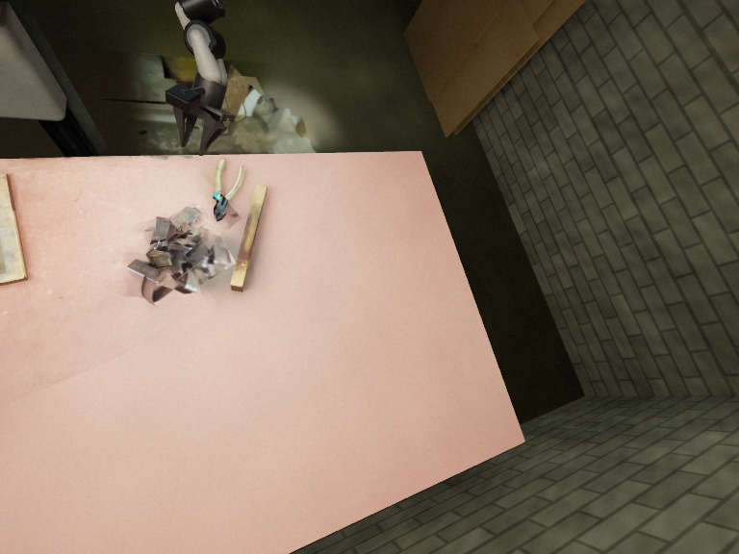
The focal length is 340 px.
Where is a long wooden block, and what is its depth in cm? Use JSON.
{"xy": [255, 217], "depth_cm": 76.0}
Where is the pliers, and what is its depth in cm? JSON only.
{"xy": [219, 214], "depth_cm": 76.5}
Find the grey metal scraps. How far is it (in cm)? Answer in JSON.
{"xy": [184, 246], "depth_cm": 70.3}
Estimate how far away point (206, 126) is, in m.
0.652
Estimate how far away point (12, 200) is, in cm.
64.6
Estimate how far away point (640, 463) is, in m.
1.173
